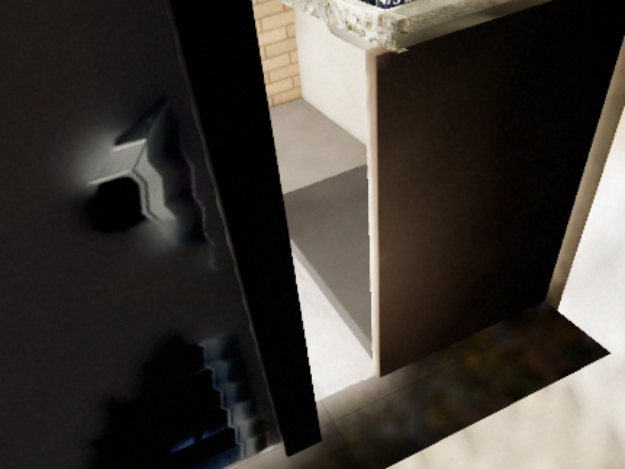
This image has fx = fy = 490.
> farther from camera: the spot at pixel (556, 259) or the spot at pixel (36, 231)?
spot at pixel (556, 259)
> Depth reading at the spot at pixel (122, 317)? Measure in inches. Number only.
29.0
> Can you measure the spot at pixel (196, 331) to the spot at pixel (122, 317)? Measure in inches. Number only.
5.2
